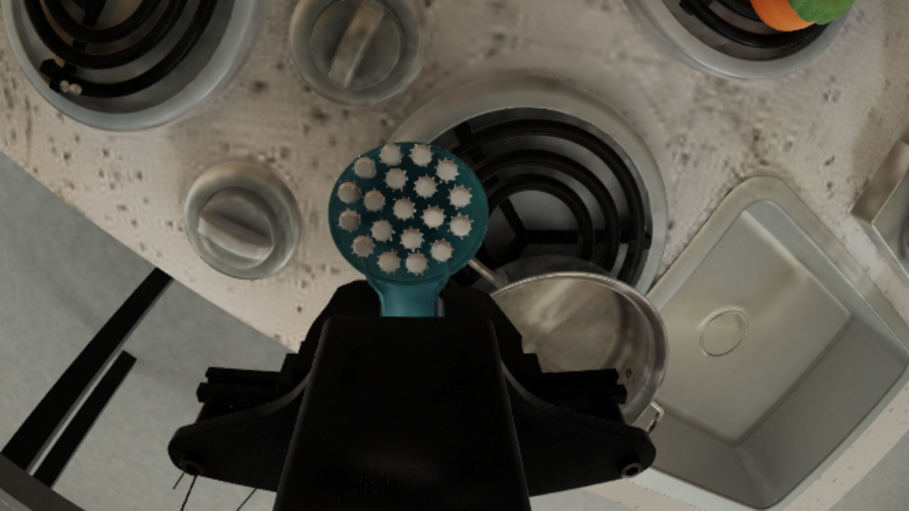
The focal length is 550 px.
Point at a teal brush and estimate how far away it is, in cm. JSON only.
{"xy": [379, 206], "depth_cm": 12.7}
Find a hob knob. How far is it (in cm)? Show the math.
Location: (236, 230)
Edge pixels: (209, 199), (267, 257)
Apparent size = sqrt((267 - 209)^2 + (257 - 199)^2) = 82 px
Real size: about 3.5 cm
Depth = focal length * real size / apparent size = 550 * 3.5 / 82 = 23.5 cm
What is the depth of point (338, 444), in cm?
6.2
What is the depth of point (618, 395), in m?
0.115
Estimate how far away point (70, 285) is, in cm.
93.6
